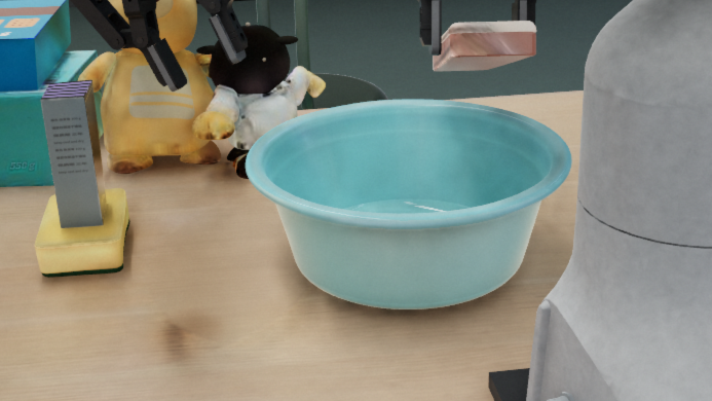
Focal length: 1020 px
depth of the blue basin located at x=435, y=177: 85.6cm
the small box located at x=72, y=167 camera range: 77.1cm
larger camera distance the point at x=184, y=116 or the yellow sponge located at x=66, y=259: The point at x=184, y=116
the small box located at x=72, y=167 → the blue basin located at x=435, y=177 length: 29.3cm
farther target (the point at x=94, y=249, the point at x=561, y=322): The point at x=94, y=249
